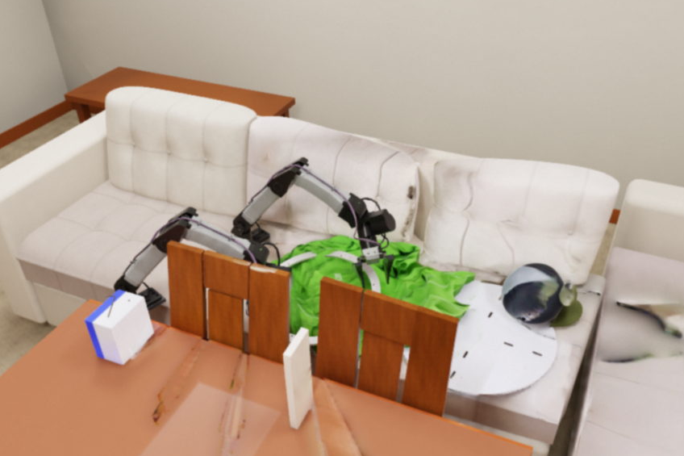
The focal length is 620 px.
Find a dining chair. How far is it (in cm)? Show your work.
Pixel: (383, 336)
Edge pixels: (318, 325), (451, 368)
Size in pixels = √((451 - 318)² + (368 - 325)²) = 140 px
Physical size ≈ 32.5 cm
Distance from the camera = focal length · physical size / size in pixels = 620 · 32.5 / 140 = 143.9 cm
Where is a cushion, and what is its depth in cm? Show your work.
Pixel: (557, 233)
Edge pixels: (432, 205), (605, 230)
Size in pixels = √((605 - 432)² + (230 - 205)²) = 175 px
Physical size ≈ 55.6 cm
Distance from the camera = focal length · physical size / size in pixels = 620 · 55.6 / 175 = 197.0 cm
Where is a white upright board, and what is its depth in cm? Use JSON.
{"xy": [298, 407], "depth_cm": 134.6}
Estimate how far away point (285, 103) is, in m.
3.335
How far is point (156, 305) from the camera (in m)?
2.016
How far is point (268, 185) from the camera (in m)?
2.021
